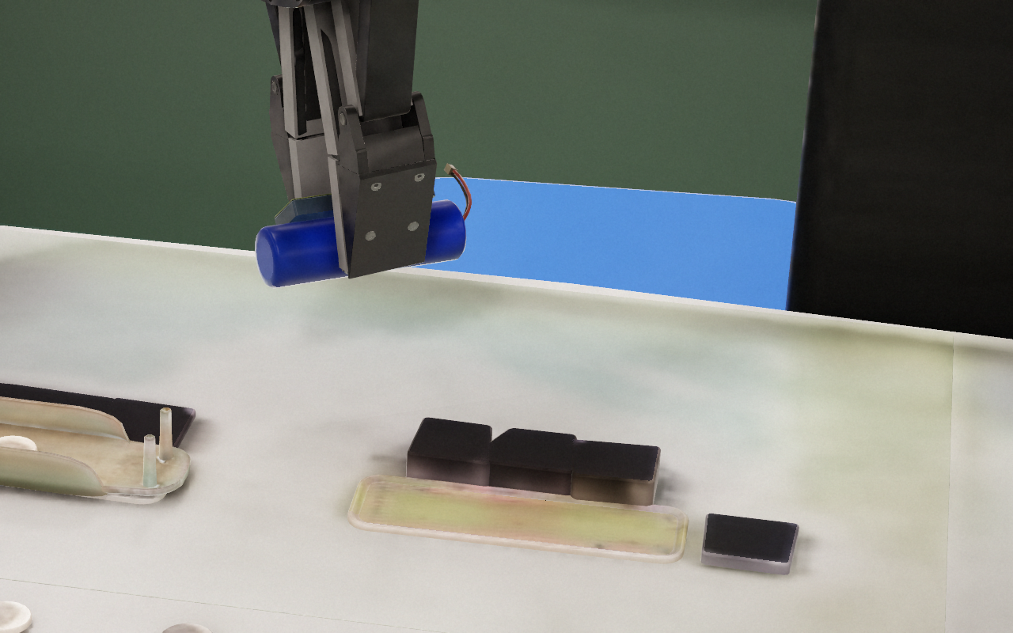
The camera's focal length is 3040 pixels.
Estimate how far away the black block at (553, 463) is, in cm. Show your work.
Real size ≈ 7.6 cm
Edge pixels: (410, 444), (658, 478)
Size in pixels = √((658 − 410)² + (478 − 444)²) = 250 px
Depth = focal length × real size / size in pixels = 3040 × 7.6 / 250 = 92.4 cm
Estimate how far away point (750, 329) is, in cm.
103.0
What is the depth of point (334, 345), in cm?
100.5
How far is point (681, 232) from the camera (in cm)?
170.7
